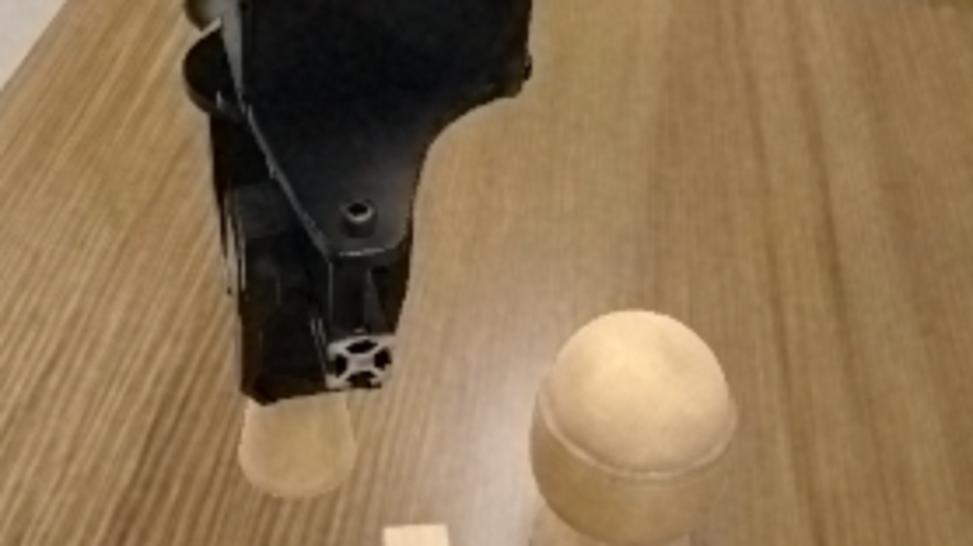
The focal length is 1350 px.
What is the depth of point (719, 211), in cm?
47.0
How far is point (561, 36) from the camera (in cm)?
55.8
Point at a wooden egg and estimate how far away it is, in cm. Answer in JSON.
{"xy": [596, 400], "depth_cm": 30.2}
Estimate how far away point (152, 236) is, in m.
0.45
